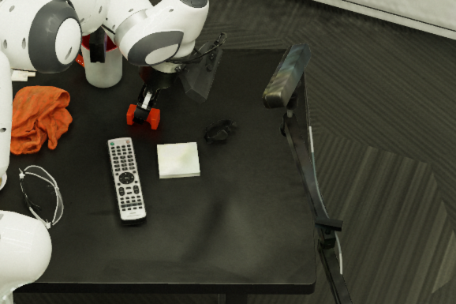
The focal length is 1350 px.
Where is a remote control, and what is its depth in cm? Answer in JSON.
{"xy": [132, 185], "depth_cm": 254.0}
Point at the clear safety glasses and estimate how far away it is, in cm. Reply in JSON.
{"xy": [39, 170], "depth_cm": 256.8}
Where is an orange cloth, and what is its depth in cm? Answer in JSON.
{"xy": [39, 117], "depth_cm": 264.8}
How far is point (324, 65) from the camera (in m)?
3.96
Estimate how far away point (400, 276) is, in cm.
346.6
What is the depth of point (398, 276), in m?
3.47
